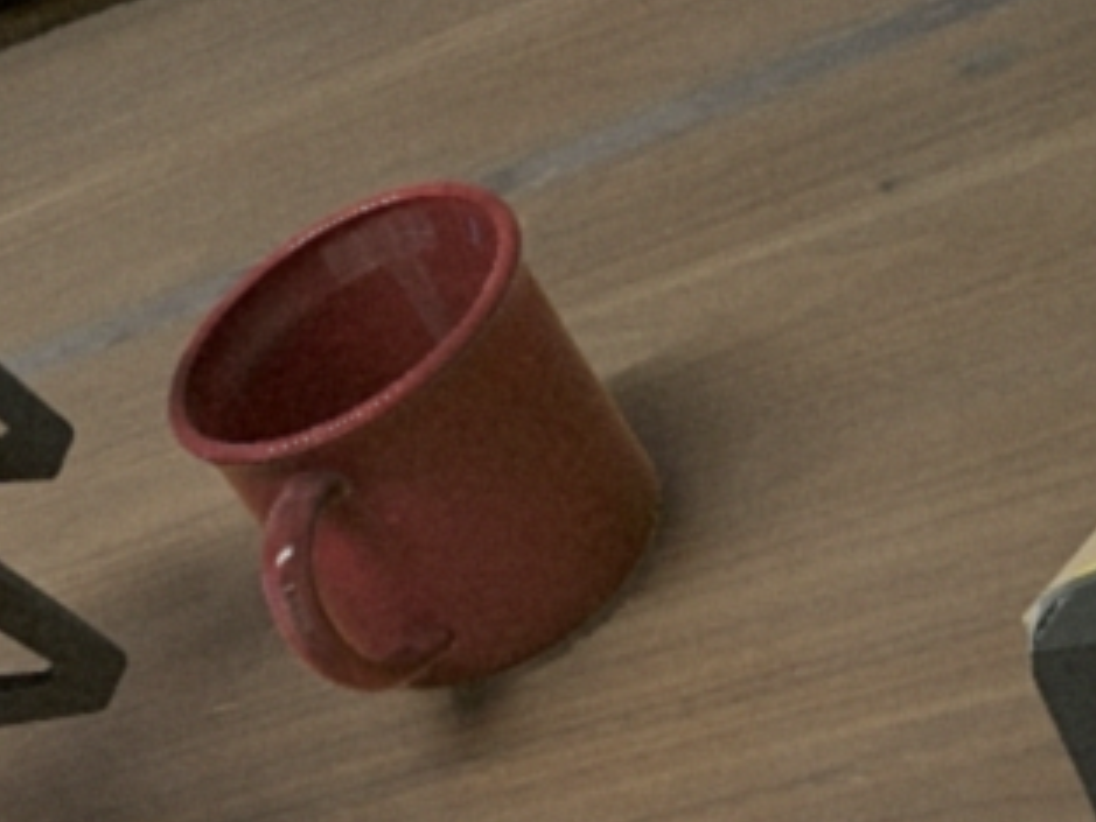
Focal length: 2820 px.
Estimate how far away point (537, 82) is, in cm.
81.5
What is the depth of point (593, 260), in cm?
73.0
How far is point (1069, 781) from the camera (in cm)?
51.4
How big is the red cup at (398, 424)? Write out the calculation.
Real span: about 11.4 cm
Endpoints: (296, 238), (528, 660)
Apparent span = sqrt((528 - 296)^2 + (660 - 238)^2) = 482 px
